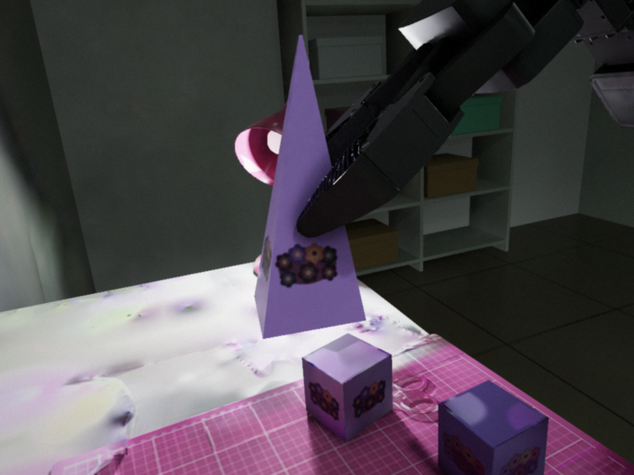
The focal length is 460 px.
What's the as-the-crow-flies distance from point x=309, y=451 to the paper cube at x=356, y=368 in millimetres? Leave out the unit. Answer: 86
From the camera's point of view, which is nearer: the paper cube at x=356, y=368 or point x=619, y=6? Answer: point x=619, y=6
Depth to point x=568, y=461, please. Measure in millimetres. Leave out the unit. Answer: 404
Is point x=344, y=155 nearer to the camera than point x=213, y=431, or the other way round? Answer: point x=344, y=155
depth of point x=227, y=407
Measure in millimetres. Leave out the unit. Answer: 493
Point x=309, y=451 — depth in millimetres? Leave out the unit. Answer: 430
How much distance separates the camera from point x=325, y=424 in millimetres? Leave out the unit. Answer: 456
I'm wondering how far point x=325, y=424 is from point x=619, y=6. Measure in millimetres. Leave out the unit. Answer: 400
